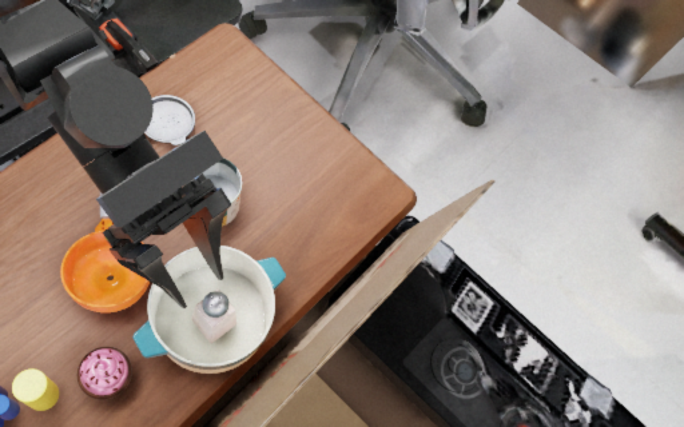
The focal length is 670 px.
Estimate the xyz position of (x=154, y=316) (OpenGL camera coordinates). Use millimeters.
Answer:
(-195, -107, -700)

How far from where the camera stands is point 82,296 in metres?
0.70

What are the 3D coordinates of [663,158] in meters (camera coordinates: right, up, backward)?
(0.906, 0.156, -1.902)

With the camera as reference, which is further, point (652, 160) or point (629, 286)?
point (652, 160)

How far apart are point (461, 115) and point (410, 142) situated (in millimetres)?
157

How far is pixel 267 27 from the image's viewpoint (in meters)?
1.82

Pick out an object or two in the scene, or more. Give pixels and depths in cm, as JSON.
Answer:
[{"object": "yellow cylinder", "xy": [26, 390], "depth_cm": 60.7}, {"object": "pink cupcake", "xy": [99, 366], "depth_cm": 63.5}, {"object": "chair", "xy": [414, 15], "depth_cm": 129.4}, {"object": "brown cardboard", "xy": [303, 398], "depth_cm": 82.9}, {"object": "salt shaker", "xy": [213, 326], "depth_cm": 66.0}]

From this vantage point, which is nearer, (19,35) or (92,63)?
(92,63)

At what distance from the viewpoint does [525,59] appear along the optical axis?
1.95 metres

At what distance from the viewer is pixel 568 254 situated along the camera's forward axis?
67.60 inches

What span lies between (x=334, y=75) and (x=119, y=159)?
130.8 cm

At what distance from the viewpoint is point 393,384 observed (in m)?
0.86

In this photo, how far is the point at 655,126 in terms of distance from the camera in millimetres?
1943

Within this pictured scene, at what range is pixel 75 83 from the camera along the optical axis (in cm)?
46.6

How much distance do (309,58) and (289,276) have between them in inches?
45.41

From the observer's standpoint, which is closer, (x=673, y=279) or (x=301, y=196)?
(x=301, y=196)

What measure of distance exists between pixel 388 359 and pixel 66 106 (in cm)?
48.8

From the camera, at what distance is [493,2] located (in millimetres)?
1425
